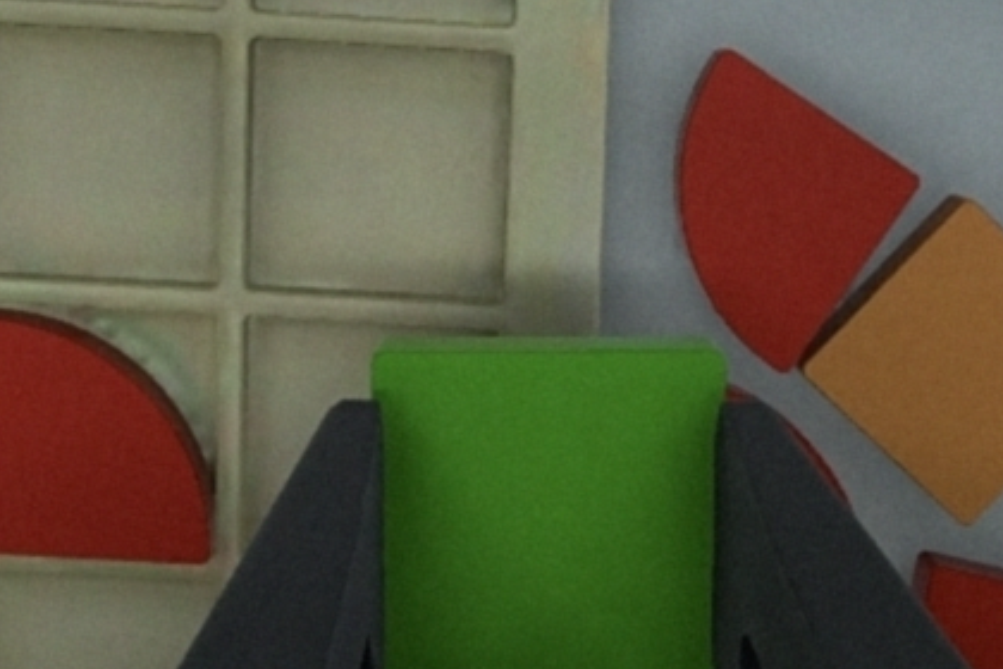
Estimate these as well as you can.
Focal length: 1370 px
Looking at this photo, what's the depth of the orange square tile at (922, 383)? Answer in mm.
~141 mm
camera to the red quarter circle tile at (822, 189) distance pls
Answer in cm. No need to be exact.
~14 cm
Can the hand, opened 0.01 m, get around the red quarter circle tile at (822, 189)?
no
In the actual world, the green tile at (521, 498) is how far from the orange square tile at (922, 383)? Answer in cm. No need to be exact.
~6 cm
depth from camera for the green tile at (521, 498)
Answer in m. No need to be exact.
~0.10 m
